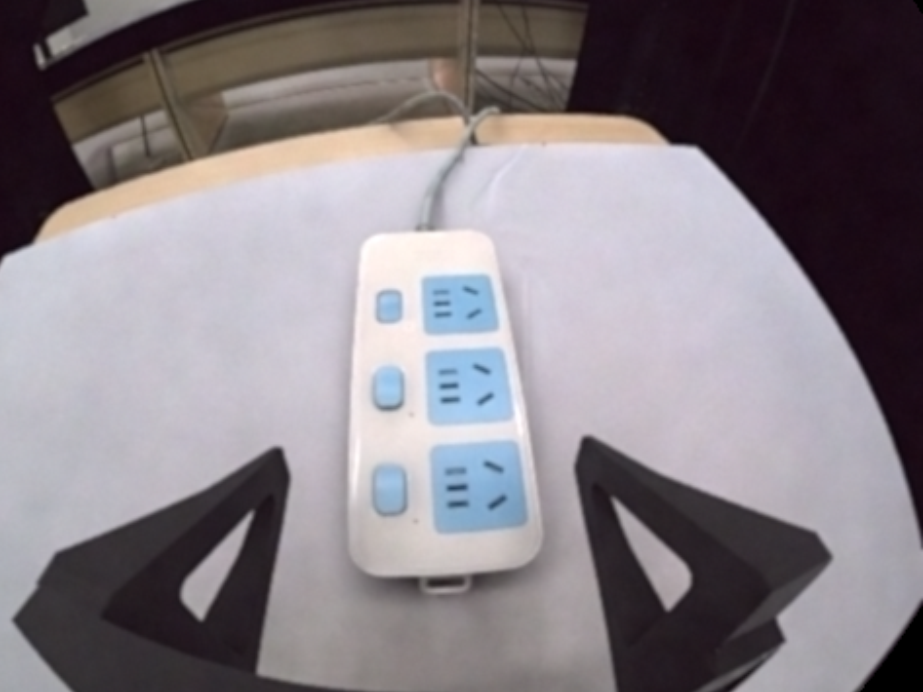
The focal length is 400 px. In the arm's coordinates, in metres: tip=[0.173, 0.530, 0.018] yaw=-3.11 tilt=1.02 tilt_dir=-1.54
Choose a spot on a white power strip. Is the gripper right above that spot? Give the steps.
White power strip: at (447, 501)
Where the gripper would land: (431, 483)
Error right in the picture ≈ 0.006 m
Error up in the picture ≈ -0.007 m
Picture right, in the arm's axes = (cos(yaw), sin(yaw)) = (cos(-3.11), sin(-3.11)) = (-1.000, -0.032)
Picture up, in the arm's axes = (-sin(yaw), cos(yaw)) = (0.032, -1.000)
Move = error right × picture right + error up × picture up = 0.006 × (-1.000, -0.032) + (-0.007) × (0.032, -1.000) = (-0.006, 0.007) m
Goal = tip + move = (0.173, 0.530) + (-0.006, 0.007) = (0.167, 0.537) m
Length of the move = √((-0.006)² + 0.007²) = 0.009 m
Lined up (within 0.02 m)? 0.009 < 0.02, so yes
